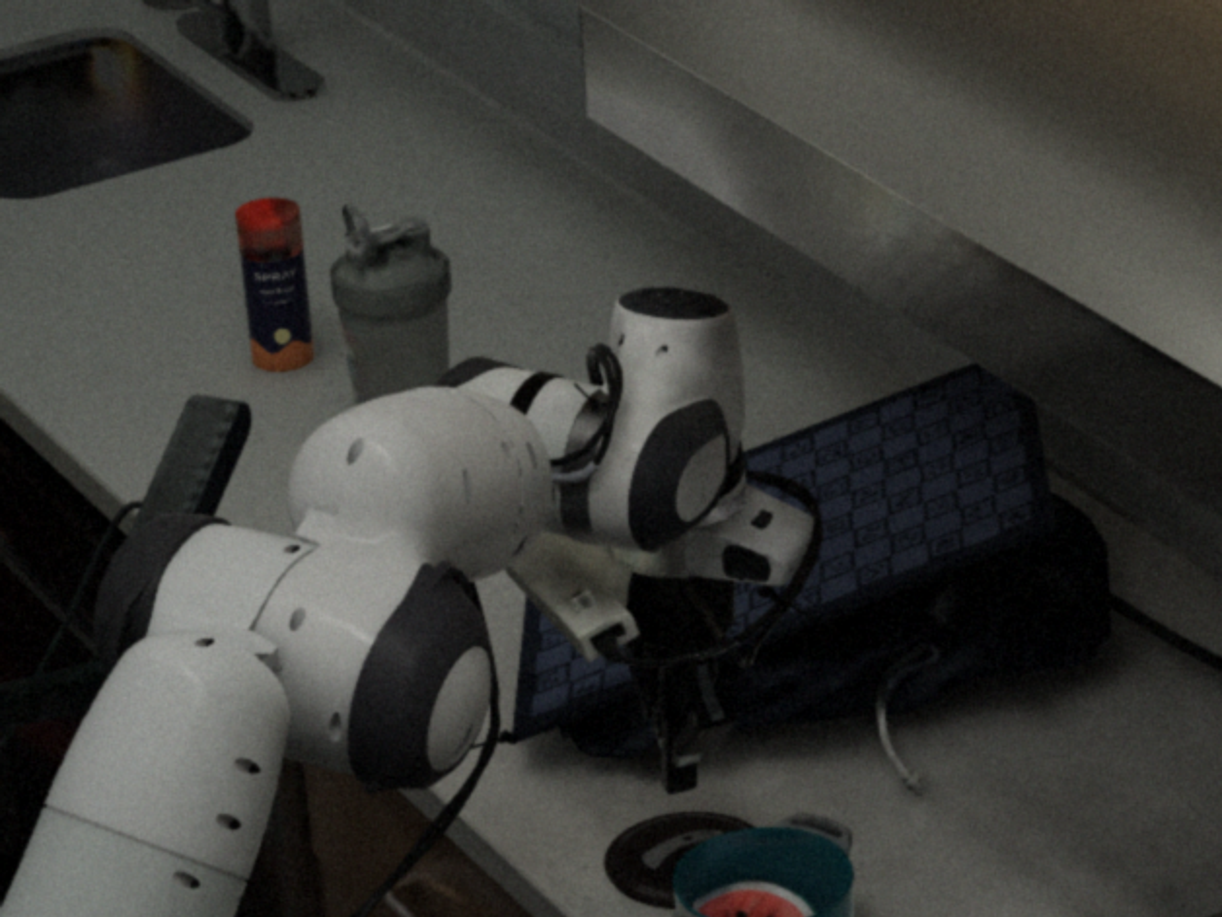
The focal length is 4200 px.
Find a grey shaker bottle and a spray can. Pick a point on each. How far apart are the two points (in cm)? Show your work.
Grey shaker bottle: at (392, 261), depth: about 315.4 cm
Spray can: at (277, 320), depth: about 343.6 cm
Gap in the image plane: about 12.1 cm
Depth gap = 343.6 - 315.4 = 28.2 cm
Distance = sqrt(gap in the image plane^2 + depth gap^2) = sqrt(12.1^2 + 28.2^2) = 30.7 cm
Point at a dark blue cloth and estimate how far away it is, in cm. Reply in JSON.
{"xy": [1020, 586], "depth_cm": 293.0}
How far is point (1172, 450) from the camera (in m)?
2.034
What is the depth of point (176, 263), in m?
3.653
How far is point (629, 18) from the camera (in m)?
2.405
